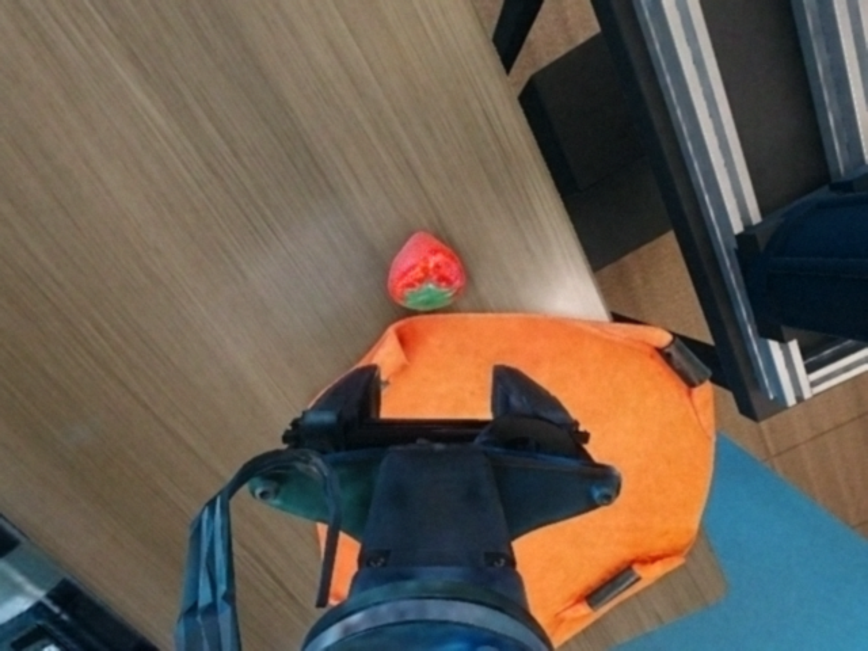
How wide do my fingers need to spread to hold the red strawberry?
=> Approximately 39 mm
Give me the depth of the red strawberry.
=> Approximately 151 mm
